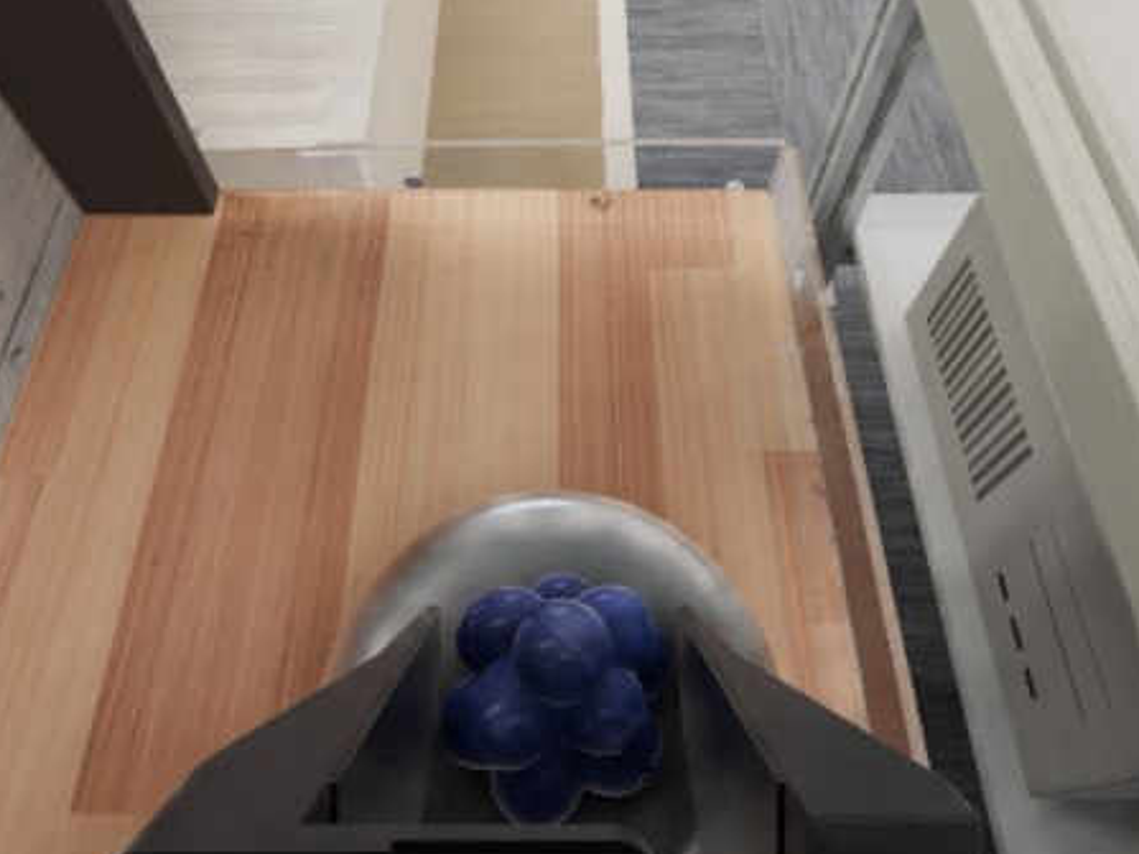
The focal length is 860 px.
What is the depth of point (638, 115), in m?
1.067
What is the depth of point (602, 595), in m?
0.160
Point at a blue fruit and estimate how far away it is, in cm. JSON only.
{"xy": [577, 679], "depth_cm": 14.5}
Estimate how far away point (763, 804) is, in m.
0.115
